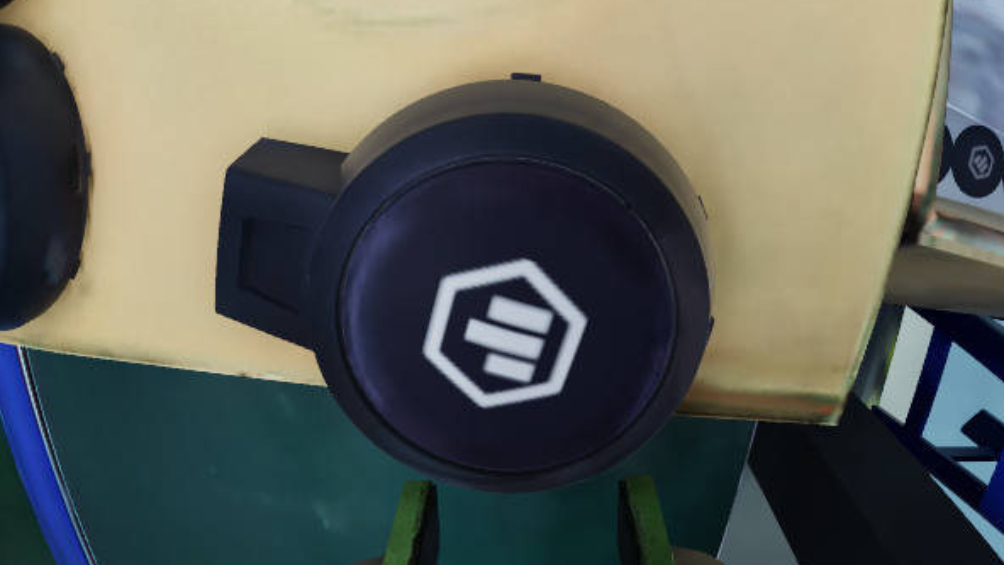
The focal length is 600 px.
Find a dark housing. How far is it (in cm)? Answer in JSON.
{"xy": [324, 216], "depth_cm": 10.9}
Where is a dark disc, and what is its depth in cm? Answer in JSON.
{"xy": [972, 180], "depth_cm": 40.4}
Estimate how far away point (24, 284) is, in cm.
11.7
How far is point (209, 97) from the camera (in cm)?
11.9
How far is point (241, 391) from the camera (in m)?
0.268
